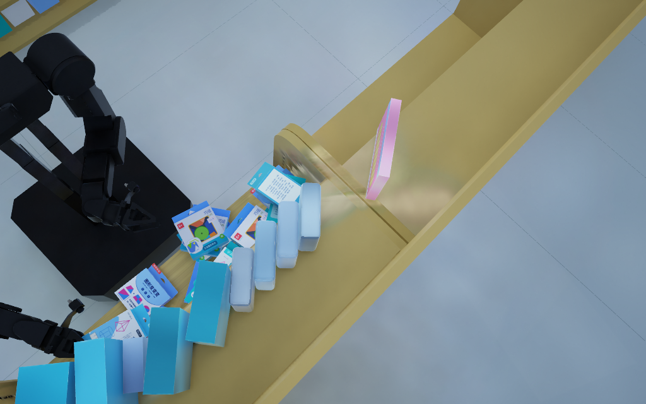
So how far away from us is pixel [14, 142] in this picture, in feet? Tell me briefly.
4.7 feet from the camera.
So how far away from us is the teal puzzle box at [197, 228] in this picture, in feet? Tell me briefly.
4.7 feet from the camera.
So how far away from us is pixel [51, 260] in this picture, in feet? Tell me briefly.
7.0 feet from the camera.
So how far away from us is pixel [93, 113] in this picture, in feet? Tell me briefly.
4.7 feet from the camera.
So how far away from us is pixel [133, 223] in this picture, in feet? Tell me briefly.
4.5 feet from the camera.
